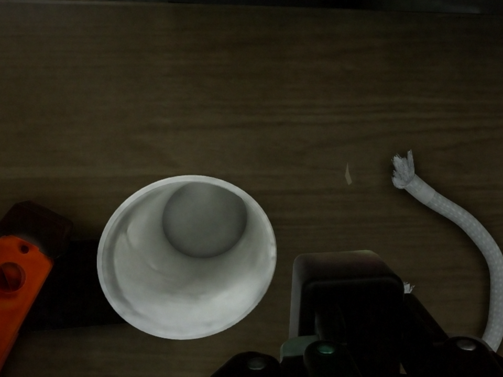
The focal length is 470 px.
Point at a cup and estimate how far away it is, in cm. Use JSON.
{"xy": [218, 266], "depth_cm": 32.1}
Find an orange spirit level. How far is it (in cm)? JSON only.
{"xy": [0, 303], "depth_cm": 31.4}
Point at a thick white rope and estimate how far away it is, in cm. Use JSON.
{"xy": [491, 331], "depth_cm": 36.2}
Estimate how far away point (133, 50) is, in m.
0.327
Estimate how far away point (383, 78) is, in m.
0.342
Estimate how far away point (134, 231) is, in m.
0.277
